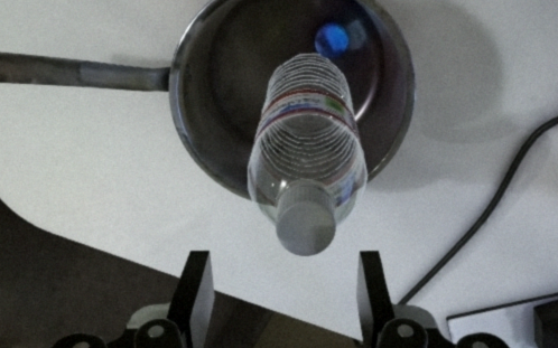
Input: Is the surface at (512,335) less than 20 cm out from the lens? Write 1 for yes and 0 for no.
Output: 0
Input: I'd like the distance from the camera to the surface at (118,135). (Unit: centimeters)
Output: 41.7
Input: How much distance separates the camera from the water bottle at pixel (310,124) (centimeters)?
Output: 24.0
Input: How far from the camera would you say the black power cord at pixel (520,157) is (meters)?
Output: 0.404
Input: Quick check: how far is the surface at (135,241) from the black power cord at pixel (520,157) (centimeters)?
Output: 35.3
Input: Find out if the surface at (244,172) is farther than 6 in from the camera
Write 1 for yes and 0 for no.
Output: 1
